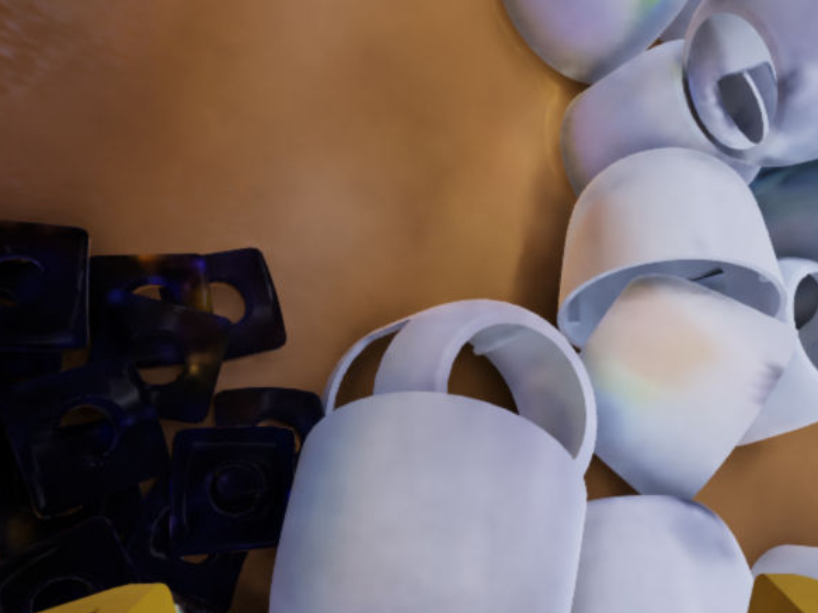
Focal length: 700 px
[INFO] sideways offset of the white housing located at <486, 580> from fingertips (meters; positive means left): -0.004
[INFO] the point at <567, 90> distance along gripper axis (meters): 0.216
[INFO] the tumbled white housing located at <654, 376> distance from fingertips (meters): 0.104
[INFO] L/R offset from the fingertips to the point at <75, 105> (meters; count left as positive): +0.096
[INFO] fingertip centering move for the point at <567, 90> (meters; use signs: + is left and up): [-0.038, +0.036]
[INFO] Hand cam up/down from the tool axis for the point at <75, 105>: up
[INFO] the point at <75, 323> height off gripper centerline, wrist view (meters; positive means up): +0.010
[INFO] end effector lateral offset to the point at <75, 323> (meters; use signs: + is left): +0.082
